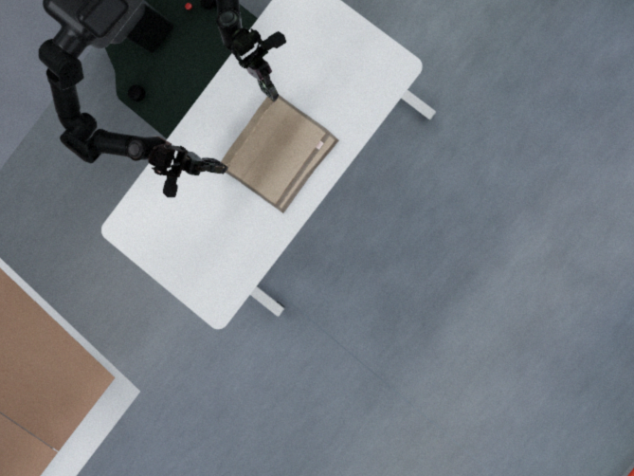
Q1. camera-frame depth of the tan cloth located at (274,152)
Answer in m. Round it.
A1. approximately 4.4 metres

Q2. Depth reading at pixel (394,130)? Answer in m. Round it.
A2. approximately 5.2 metres

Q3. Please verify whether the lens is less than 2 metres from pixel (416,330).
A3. no

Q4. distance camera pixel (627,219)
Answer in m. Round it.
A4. approximately 5.0 metres

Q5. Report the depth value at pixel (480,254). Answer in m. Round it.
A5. approximately 5.1 metres

